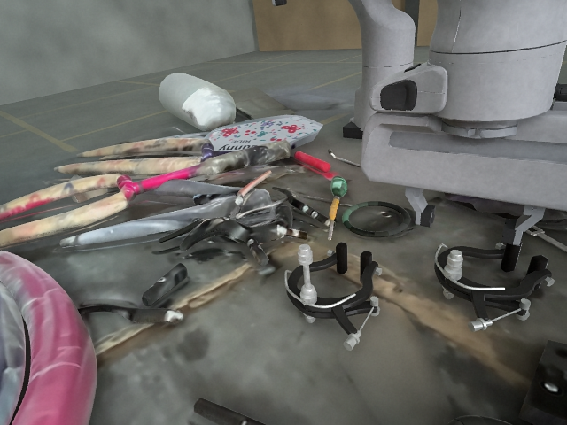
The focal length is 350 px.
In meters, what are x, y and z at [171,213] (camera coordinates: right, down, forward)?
(-0.176, 0.002, 0.552)

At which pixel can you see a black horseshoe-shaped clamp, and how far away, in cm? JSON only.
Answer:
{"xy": [443, 263], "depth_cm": 39.7}

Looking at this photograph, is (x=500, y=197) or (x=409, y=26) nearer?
(x=500, y=197)

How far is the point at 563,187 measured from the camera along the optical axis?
0.263m

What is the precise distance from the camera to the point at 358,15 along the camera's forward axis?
745 mm

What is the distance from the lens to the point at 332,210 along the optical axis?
1.755ft

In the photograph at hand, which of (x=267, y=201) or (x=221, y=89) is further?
(x=221, y=89)

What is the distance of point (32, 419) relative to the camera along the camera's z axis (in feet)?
0.858

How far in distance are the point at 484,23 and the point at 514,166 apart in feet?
0.367

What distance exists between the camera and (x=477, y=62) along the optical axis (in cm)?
23.6

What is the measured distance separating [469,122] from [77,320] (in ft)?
1.379

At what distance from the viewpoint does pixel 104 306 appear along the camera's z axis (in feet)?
1.387

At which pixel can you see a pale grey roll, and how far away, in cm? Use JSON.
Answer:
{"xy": [198, 106], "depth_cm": 95.8}

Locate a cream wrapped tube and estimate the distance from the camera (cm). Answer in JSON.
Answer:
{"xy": [159, 166], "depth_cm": 71.0}

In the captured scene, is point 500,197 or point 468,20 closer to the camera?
point 468,20

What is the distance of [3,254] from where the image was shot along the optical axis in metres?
0.475

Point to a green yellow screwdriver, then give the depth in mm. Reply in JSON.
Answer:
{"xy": [339, 189], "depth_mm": 596}

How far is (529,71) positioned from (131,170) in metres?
0.686

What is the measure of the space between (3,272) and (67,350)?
200 mm

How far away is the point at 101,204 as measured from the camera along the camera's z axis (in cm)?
59.6

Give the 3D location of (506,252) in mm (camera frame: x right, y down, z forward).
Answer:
(251, 45, 397)
